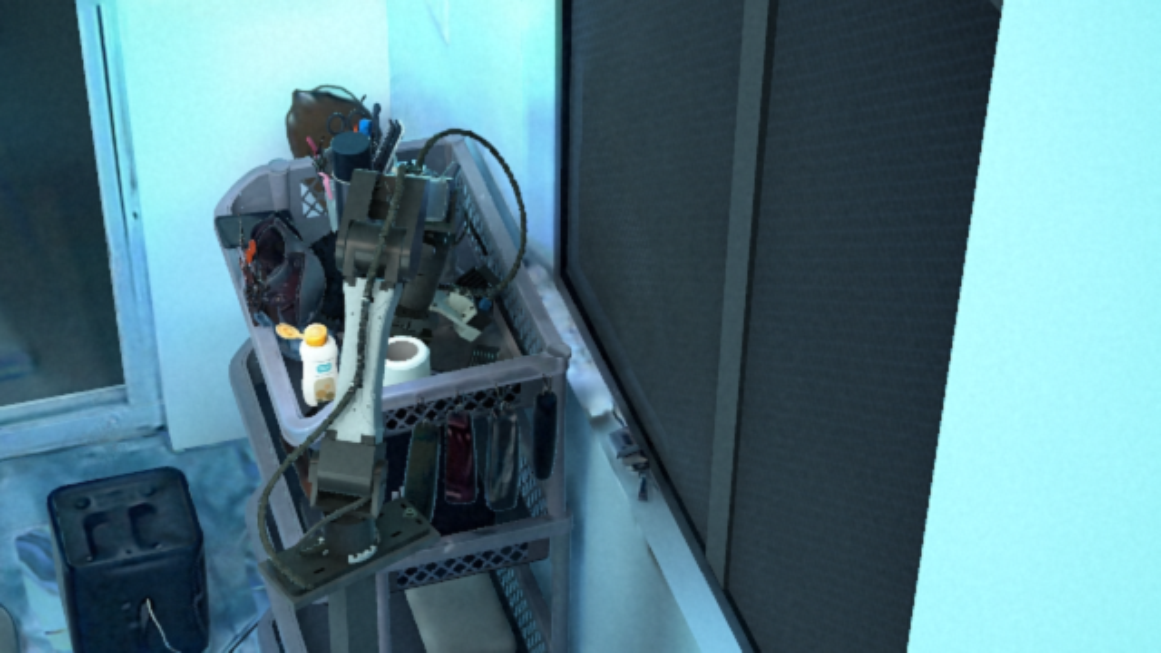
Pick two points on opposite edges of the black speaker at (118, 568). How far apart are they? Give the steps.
Real size: about 24.2 cm
Opposite edges: (56, 577), (204, 556)
Size in pixels = sqrt((204 - 56)^2 + (577 - 556)^2) = 149 px
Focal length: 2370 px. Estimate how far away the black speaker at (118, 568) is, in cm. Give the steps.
Depth = focal length * real size / size in pixels = 2370 * 24.2 / 149 = 384.9 cm
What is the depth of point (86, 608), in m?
3.789
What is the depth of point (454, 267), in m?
3.254
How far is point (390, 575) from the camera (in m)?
3.240
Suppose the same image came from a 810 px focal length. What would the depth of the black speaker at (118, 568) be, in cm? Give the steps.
Depth = focal length * real size / size in pixels = 810 * 24.2 / 149 = 131.6 cm
